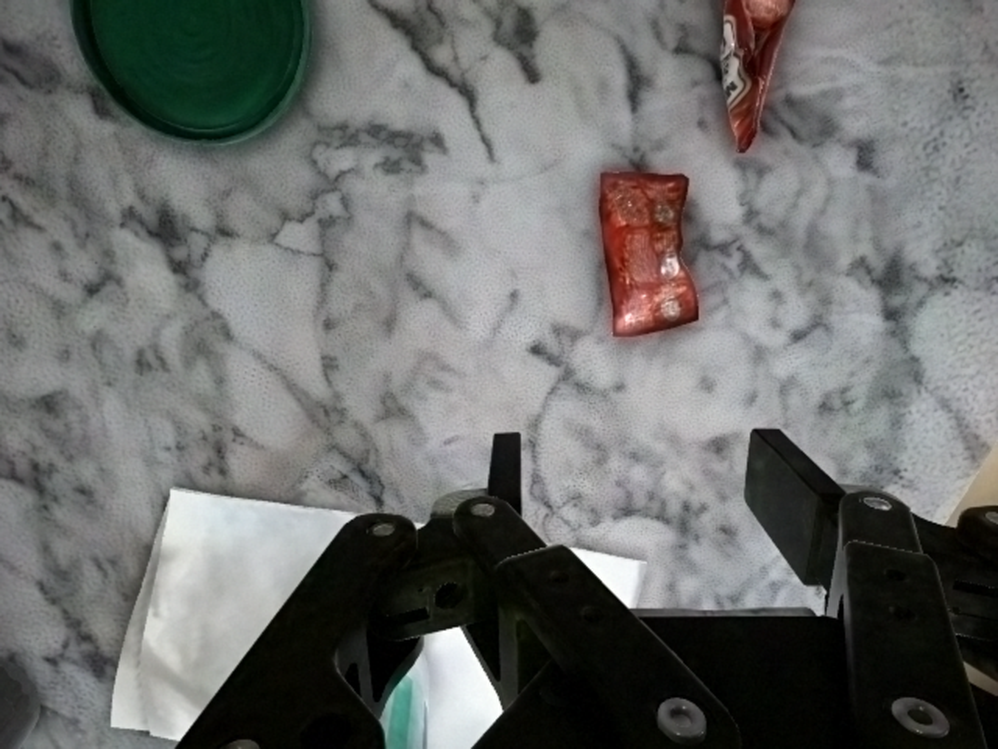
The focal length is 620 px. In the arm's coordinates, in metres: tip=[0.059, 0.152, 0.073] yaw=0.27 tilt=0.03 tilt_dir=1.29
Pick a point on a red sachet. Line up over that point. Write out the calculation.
Red sachet: pixel (654, 295)
Spot straight below the gripper: (581, 357)
Offset right in the picture ~ 0.029 m
Offset up in the picture ~ 0.028 m
Picture right, in the arm's axes = (cos(yaw), sin(yaw)) = (cos(0.27), sin(0.27)) = (0.964, 0.267)
Picture up, in the arm's axes = (-sin(yaw), cos(yaw)) = (-0.267, 0.964)
Move = offset right * picture right + offset up * picture up = 0.029 * (0.964, 0.267) + 0.028 * (-0.267, 0.964) = (0.020, 0.035) m
New position = tip + move = (0.059, 0.152) + (0.020, 0.035) = (0.079, 0.187) m
Distance to move = sqrt(0.020**2 + 0.035**2) = 0.040 m
Lined up before moving (within 0.02 m)? 0.040 >= 0.02, so no
